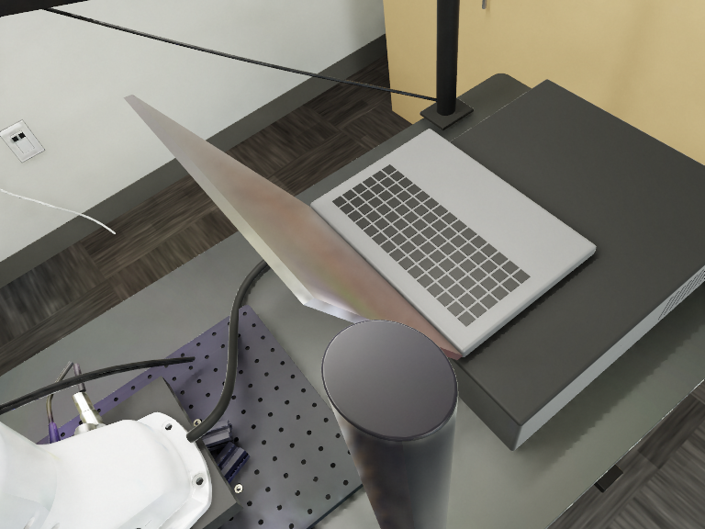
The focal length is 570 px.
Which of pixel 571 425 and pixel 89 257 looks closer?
pixel 571 425

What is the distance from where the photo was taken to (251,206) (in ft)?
1.64

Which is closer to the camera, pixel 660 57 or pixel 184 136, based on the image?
pixel 184 136

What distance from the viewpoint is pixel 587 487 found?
642 mm

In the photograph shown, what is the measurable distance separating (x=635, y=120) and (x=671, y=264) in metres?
0.79

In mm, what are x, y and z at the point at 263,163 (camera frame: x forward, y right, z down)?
(2130, -330, -374)

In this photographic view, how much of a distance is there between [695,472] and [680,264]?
89.6 cm

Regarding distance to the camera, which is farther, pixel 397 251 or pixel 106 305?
pixel 106 305

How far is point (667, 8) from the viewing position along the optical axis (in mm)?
1135

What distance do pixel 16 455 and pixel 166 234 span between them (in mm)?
1580

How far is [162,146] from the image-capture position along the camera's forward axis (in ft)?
6.59

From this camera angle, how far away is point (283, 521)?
0.65 metres

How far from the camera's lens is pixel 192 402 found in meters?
0.75

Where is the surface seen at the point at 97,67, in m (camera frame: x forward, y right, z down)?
(1.705, -0.759, -0.587)

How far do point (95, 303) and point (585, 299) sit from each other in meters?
1.61

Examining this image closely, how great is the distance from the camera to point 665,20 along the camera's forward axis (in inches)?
45.35

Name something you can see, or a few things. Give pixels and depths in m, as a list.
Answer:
- open laptop [485, 245]: 0.726 m

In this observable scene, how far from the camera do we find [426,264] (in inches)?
28.27
